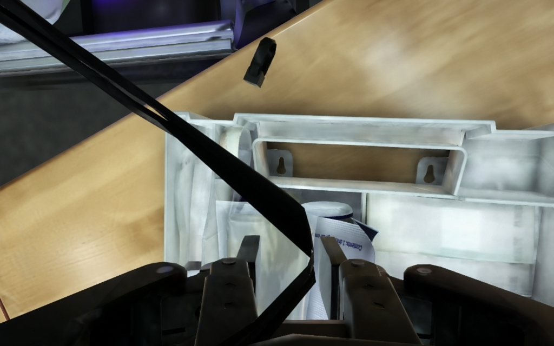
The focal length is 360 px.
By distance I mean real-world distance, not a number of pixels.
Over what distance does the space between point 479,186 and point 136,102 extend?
206mm

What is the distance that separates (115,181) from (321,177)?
157mm

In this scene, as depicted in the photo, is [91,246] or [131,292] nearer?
[131,292]

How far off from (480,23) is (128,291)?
237 millimetres

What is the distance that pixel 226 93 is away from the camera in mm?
253

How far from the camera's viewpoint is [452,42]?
222 millimetres

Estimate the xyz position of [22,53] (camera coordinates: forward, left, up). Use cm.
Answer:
(38.9, 27.3, 12.9)

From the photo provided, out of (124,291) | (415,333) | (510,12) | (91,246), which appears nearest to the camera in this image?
(415,333)

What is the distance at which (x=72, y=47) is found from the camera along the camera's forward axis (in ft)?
0.331

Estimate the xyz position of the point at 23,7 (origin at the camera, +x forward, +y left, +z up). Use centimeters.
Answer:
(9.6, 6.7, 4.4)

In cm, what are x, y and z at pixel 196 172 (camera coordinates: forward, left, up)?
(25.2, 5.6, 0.1)

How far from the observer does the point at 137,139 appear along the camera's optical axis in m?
0.270

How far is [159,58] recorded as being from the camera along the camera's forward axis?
0.368 meters

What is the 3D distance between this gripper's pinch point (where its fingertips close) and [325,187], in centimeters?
5.9

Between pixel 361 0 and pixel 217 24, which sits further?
pixel 217 24

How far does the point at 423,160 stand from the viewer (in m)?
0.228

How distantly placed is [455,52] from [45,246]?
13.20 inches

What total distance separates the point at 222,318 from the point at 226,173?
0.120ft

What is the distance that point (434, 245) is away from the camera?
0.716 ft

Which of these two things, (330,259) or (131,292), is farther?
(330,259)

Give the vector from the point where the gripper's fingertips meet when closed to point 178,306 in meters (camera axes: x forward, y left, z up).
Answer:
(-0.055, 0.033, -0.001)

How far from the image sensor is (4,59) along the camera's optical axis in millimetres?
397

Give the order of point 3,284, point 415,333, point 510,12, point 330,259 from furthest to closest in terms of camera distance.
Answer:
point 3,284
point 510,12
point 330,259
point 415,333

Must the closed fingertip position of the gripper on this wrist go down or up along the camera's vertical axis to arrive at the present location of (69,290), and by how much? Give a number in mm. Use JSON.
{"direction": "down", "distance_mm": 58}

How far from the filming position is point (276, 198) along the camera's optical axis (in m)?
0.086

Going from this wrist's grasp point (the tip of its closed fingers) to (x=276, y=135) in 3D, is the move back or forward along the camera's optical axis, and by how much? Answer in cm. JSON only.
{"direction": "forward", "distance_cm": 7.0}

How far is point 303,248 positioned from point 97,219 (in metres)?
0.252
